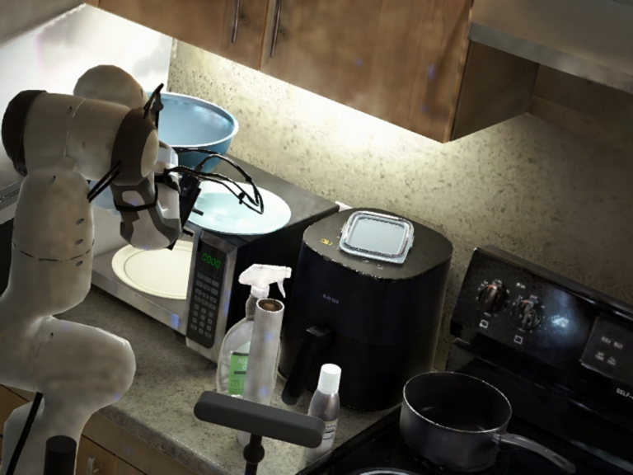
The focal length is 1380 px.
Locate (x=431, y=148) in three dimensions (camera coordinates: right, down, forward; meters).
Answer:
(0.224, -0.174, 2.678)

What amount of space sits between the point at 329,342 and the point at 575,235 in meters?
0.498

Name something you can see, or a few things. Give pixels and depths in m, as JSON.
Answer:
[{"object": "white tube", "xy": [260, 361], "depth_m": 2.381}, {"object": "black air fryer", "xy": [355, 298], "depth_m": 2.520}, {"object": "dark gray saucepan", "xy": [468, 414], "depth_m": 2.528}, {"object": "clear lunch box lid", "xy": [363, 222], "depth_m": 2.682}]

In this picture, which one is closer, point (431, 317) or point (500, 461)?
point (500, 461)

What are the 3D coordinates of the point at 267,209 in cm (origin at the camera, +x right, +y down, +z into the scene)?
(-9.6, -5.6, 269.7)

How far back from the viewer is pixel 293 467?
7.953ft

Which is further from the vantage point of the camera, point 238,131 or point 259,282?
point 238,131

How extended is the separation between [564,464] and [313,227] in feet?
2.227

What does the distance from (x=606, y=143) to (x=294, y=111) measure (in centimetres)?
69.9

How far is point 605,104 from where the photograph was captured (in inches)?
95.86

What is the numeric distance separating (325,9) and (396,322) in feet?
1.927

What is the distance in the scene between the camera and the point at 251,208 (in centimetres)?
238.3

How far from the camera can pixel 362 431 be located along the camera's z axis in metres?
2.444

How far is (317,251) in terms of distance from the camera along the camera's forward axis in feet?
8.365

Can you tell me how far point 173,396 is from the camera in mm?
2577

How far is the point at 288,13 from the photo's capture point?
243.4 centimetres

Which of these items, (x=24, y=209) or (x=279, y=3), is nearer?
(x=24, y=209)

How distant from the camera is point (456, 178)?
266.2cm
